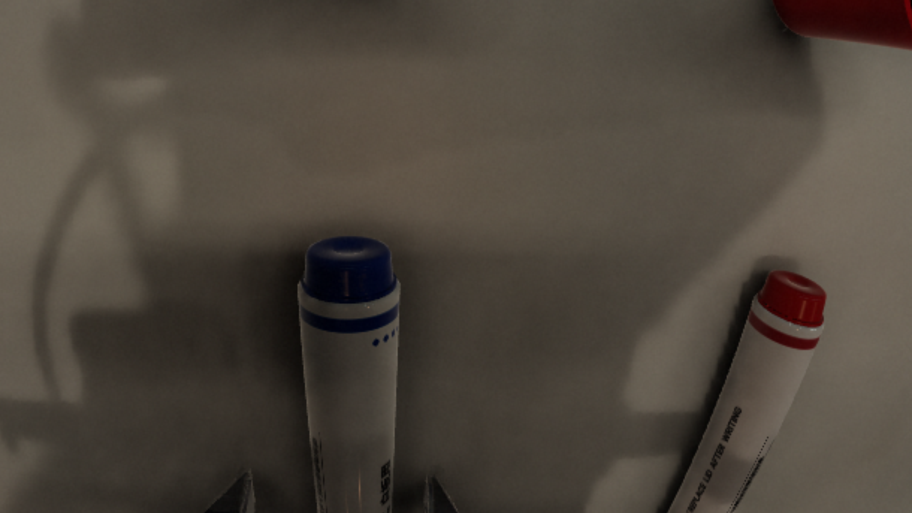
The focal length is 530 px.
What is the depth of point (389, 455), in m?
0.09
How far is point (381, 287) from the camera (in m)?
0.08
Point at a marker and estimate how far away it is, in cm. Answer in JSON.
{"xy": [344, 326], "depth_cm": 7.5}
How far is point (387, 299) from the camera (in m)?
0.08
